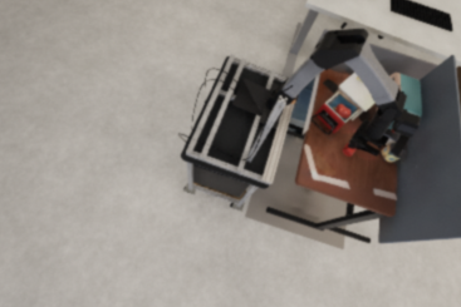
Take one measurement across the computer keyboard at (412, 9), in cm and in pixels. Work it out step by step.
Real span ≈ 35.7 cm
Opposite edges: (390, 2), (452, 22)
Span in the image = √((452 - 390)² + (22 - 2)²) = 65 px
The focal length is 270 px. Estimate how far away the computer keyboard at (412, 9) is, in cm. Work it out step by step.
Distance from the camera = focal length × real span / span in the image = 270 × 35.7 / 65 = 148.3 cm
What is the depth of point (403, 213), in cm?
97.4
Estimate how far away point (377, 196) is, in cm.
101.8
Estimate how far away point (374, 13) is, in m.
1.387
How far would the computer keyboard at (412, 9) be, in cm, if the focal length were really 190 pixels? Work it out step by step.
Distance from the camera = focal length × real span / span in the image = 190 × 35.7 / 65 = 104.4 cm
